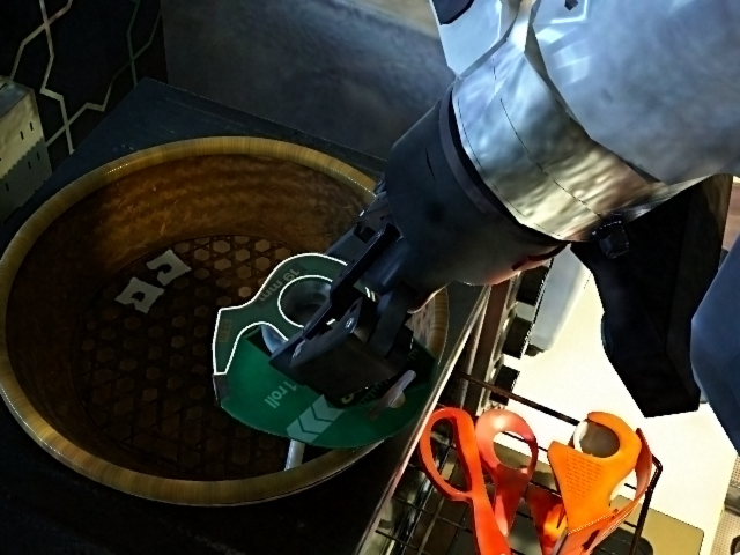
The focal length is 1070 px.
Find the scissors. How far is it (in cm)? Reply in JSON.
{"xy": [509, 487], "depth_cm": 70.5}
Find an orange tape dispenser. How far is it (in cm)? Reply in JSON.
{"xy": [581, 507], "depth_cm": 64.7}
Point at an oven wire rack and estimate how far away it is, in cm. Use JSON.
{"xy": [497, 389], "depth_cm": 74.5}
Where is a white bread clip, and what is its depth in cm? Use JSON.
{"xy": [169, 256], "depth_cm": 66.6}
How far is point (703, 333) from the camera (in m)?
0.291
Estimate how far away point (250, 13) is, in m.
0.839
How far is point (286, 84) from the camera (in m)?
0.873
